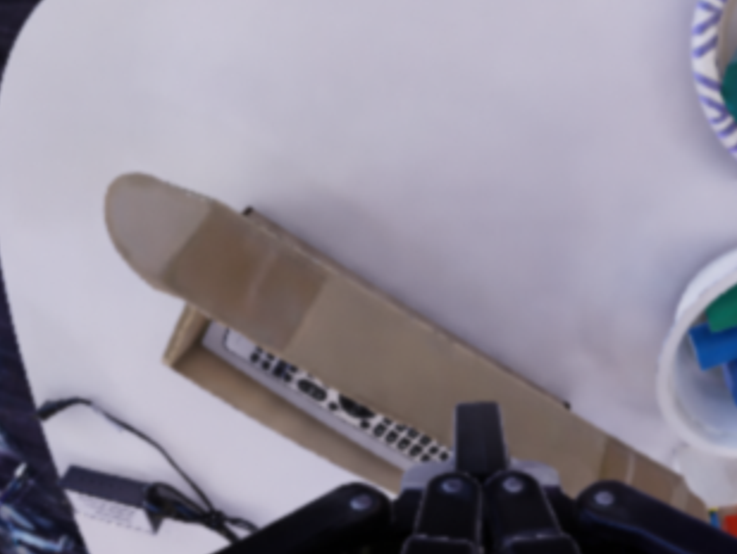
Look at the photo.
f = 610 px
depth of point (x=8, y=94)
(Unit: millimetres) 379
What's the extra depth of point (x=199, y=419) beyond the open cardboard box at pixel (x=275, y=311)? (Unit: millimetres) 277
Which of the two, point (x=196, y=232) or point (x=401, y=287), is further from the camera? point (x=401, y=287)
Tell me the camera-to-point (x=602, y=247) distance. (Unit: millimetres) 352
